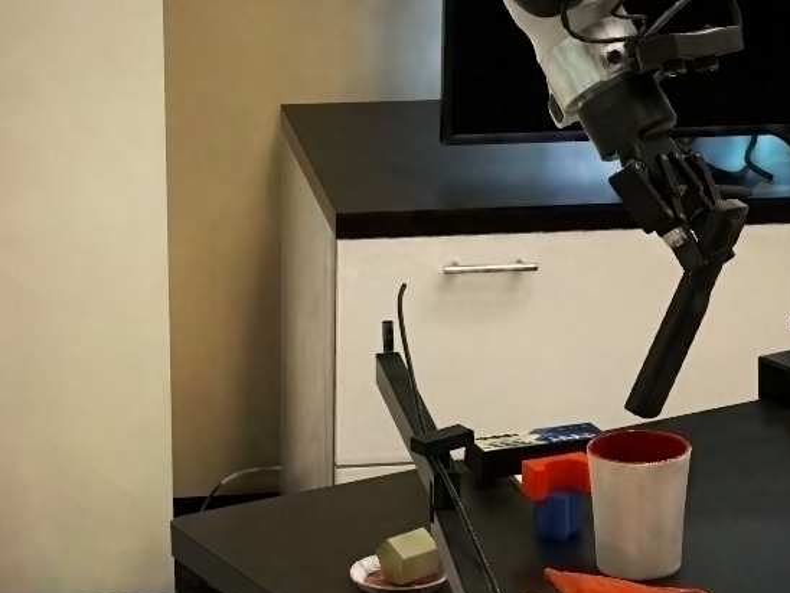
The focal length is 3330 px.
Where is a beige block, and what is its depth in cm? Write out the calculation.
Location: (411, 560)
Endpoints: (400, 534), (416, 579)
Apparent span = √((416 - 400)² + (579 - 534)²) = 48 px
Actual span ≈ 4.2 cm
Distance = focal length × actual span / apparent span = 3330 × 4.2 / 48 = 291.4 cm
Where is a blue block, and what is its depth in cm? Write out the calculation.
Location: (548, 523)
Endpoints: (557, 490), (557, 539)
Apparent span = 539 - 490 = 49 px
Actual span ≈ 4.4 cm
Distance = focal length × actual span / apparent span = 3330 × 4.4 / 49 = 299.0 cm
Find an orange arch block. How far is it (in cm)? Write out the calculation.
Location: (544, 473)
Endpoints: (552, 456), (557, 490)
Apparent span = √((557 - 552)² + (490 - 456)²) = 34 px
Actual span ≈ 3.2 cm
Distance = focal length × actual span / apparent span = 3330 × 3.2 / 34 = 313.4 cm
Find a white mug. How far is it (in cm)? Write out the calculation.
Location: (652, 531)
Endpoints: (638, 429), (638, 579)
Apparent span = 579 - 429 = 150 px
Actual span ≈ 13.6 cm
Distance = focal length × actual span / apparent span = 3330 × 13.6 / 150 = 301.9 cm
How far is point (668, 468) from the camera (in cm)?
285.1
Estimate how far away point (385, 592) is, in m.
2.84
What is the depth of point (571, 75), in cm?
284.0
